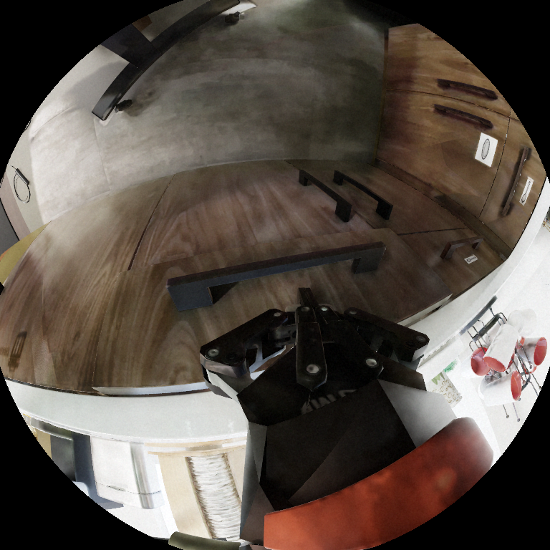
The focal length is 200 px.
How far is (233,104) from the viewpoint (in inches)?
21.91

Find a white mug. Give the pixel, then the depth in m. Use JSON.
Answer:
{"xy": [485, 357], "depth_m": 0.297}

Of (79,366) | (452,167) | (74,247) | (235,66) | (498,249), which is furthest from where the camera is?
(235,66)

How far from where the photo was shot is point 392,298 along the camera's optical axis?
0.18 metres

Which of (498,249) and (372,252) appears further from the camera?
(498,249)

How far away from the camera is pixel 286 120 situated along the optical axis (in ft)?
2.15

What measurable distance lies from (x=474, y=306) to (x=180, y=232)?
1.572ft

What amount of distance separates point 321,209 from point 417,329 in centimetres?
27.3

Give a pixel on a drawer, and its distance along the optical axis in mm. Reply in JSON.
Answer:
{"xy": [492, 213], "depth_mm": 312}

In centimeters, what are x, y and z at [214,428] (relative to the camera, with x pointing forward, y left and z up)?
(11.3, 4.5, -11.4)

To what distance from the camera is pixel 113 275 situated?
23.0 centimetres

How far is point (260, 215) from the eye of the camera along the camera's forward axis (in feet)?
1.11

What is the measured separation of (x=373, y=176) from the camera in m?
0.59

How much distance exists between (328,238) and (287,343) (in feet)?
0.57

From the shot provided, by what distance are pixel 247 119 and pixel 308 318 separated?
2.700ft

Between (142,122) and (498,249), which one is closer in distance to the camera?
(498,249)

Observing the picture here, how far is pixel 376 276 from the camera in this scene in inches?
8.07

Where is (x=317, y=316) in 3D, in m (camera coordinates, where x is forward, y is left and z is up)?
(0.120, -0.026, -0.026)

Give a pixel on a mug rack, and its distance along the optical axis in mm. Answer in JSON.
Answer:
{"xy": [489, 325], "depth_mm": 329}

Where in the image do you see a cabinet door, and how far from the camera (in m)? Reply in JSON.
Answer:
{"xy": [462, 150], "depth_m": 0.339}

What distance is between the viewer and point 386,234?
0.27 meters
